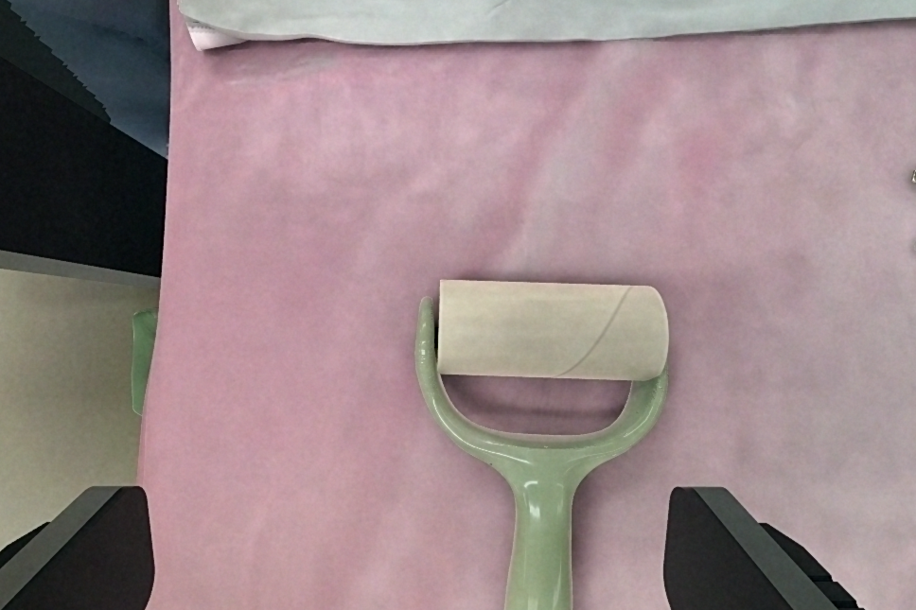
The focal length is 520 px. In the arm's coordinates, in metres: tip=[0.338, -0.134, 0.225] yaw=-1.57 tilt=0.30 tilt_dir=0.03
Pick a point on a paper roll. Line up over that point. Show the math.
Paper roll: at (588, 329)
Where the gripper would land: (426, 399)
Error right in the image ~ 0.070 m
Error up in the image ~ 0.031 m
Image right, in the arm's axes = (cos(yaw), sin(yaw)) = (cos(-1.57), sin(-1.57)) = (0.001, -1.000)
Image up, in the arm's axes = (-sin(yaw), cos(yaw)) = (1.000, 0.001)
Move = error right * image right + error up * image up = 0.070 * (0.001, -1.000) + 0.031 * (1.000, 0.001) = (0.031, -0.070) m
Target = tip + move = (0.338, -0.134) + (0.031, -0.070) = (0.369, -0.204) m
Distance to move = sqrt(0.031**2 + (-0.070)**2) = 0.077 m
Lined up already (within 0.02 m)? 0.077 >= 0.02, so no
